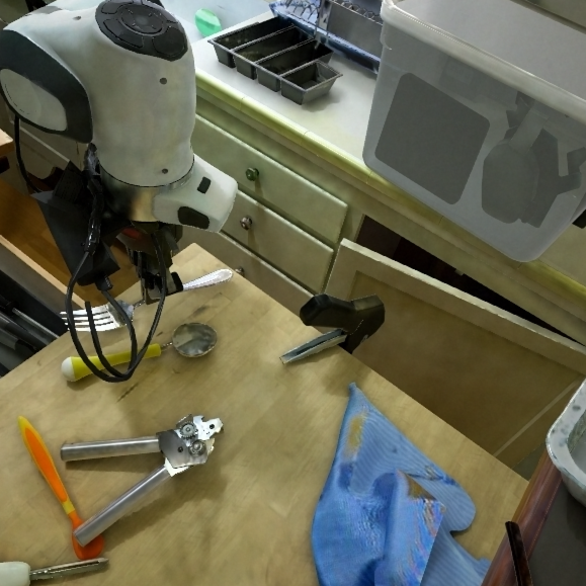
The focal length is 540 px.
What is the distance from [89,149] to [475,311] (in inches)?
28.26

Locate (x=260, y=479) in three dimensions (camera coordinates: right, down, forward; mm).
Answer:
(-36, 206, 596)

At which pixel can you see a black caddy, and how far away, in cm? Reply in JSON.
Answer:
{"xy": [308, 80], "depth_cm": 117.9}

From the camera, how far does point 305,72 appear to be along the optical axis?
45.32 inches

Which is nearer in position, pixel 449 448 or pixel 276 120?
pixel 449 448

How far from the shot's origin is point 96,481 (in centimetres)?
56.4

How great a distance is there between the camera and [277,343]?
71.5cm

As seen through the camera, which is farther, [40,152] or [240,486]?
[40,152]

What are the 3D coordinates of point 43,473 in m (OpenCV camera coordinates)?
(-0.255, 0.184, 0.549)

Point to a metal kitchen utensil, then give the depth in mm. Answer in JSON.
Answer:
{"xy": [200, 434], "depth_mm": 579}

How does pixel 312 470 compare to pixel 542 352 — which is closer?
pixel 312 470

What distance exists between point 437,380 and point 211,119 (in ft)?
2.503

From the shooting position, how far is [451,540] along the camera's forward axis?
0.578 m

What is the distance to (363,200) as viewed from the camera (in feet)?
3.549

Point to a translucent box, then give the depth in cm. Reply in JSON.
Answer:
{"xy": [494, 134], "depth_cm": 80.9}

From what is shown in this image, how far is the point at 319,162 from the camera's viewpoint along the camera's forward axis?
3.530ft

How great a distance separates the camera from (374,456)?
24.45 inches

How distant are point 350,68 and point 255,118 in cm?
31.4

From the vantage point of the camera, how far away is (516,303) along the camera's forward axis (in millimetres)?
1003

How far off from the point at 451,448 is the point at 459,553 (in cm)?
12.4

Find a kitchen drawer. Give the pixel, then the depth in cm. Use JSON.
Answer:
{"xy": [256, 179], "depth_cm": 121.4}
